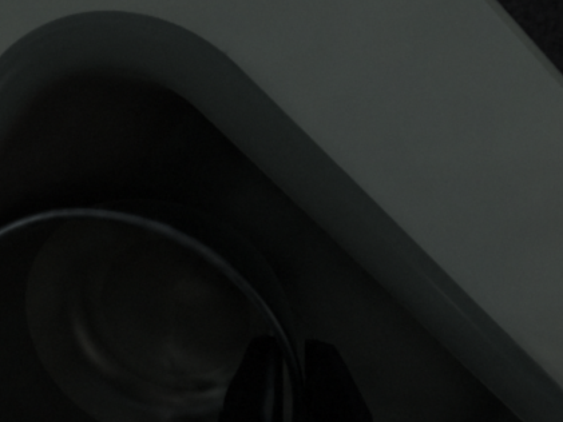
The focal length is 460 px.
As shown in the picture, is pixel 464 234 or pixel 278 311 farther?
pixel 278 311

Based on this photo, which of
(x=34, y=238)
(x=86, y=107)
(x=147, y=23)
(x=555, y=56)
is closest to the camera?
(x=147, y=23)

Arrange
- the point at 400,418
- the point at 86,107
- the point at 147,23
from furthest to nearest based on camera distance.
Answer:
the point at 400,418 → the point at 86,107 → the point at 147,23

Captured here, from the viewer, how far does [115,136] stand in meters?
0.154

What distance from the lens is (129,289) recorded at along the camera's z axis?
0.188 m

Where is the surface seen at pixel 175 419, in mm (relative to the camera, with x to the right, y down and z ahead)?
(-45, 89, 195)

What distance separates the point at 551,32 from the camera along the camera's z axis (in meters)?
0.652

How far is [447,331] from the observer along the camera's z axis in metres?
0.113

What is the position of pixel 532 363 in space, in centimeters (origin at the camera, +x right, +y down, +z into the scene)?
(6.4, 3.9, 11.4)

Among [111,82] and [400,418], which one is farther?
[400,418]

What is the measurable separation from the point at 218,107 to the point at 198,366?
12.7cm

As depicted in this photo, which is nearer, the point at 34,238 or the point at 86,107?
the point at 86,107

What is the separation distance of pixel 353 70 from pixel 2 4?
3.33 inches

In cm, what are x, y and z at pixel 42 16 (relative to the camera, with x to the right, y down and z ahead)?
(-5.6, -4.6, 11.2)

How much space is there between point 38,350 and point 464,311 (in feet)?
0.526

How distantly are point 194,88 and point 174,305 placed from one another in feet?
0.352

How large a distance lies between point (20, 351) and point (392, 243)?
0.488 ft

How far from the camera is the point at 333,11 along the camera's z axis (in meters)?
0.101

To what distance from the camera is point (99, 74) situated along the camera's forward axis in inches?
4.42

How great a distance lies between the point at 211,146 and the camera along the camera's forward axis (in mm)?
181

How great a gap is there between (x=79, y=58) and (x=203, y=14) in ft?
0.099

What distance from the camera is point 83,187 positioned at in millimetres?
166

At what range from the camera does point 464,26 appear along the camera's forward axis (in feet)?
0.321
